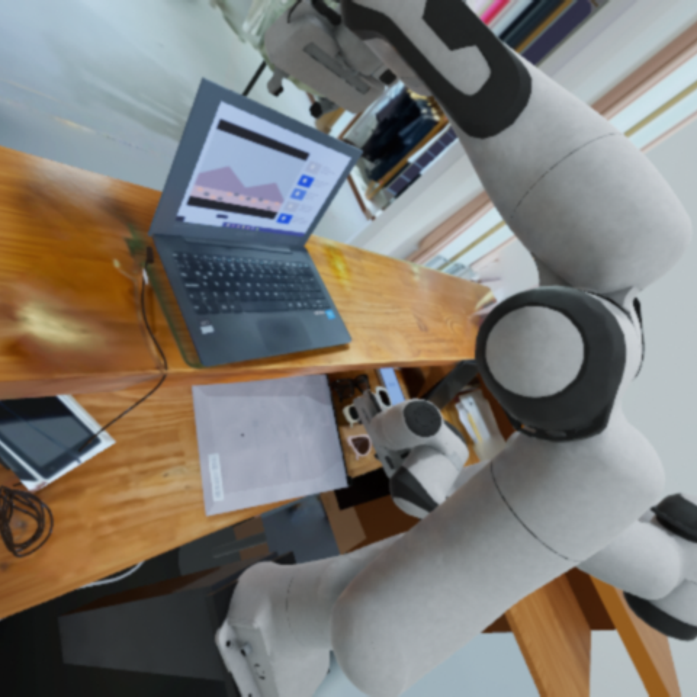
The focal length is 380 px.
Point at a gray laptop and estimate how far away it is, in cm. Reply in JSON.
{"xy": [272, 298], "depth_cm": 69.0}
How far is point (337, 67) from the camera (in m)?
0.545
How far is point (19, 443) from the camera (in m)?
0.483
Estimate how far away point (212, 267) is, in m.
0.626
